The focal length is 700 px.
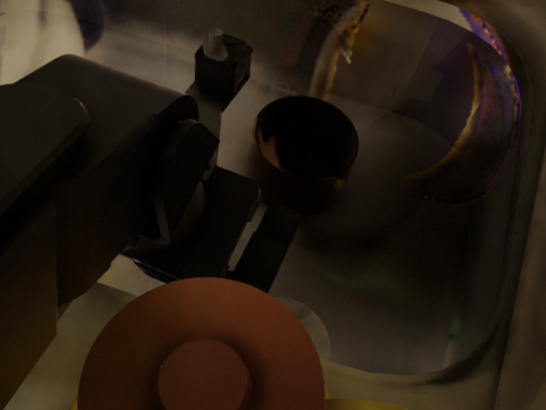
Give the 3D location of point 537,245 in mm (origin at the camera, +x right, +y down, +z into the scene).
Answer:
(126, 19, 351)

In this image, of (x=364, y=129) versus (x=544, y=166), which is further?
(x=364, y=129)

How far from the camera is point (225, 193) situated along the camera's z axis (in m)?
0.377

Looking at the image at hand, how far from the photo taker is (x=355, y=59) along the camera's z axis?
0.544 meters

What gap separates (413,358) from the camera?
18.61 inches

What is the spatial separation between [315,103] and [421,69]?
83 millimetres

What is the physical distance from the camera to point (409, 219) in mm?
533

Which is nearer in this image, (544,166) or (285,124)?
(544,166)

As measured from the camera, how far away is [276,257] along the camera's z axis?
15.19 inches

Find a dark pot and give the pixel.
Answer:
(290,152)

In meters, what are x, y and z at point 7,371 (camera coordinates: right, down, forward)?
(-0.083, 0.052, 0.213)

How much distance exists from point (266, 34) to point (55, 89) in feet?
1.046

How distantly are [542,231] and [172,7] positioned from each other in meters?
0.332

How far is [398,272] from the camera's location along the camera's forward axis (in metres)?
0.508

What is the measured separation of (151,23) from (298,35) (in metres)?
0.122

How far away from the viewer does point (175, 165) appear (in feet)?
0.932

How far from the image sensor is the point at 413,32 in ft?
1.671

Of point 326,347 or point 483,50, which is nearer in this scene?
point 326,347
